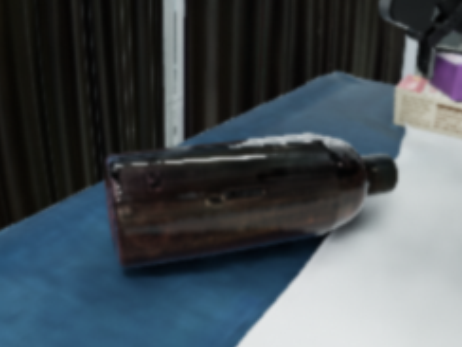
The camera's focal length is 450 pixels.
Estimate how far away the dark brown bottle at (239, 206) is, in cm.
25.6
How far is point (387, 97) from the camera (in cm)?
60.4
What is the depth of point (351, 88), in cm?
64.8
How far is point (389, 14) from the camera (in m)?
0.130
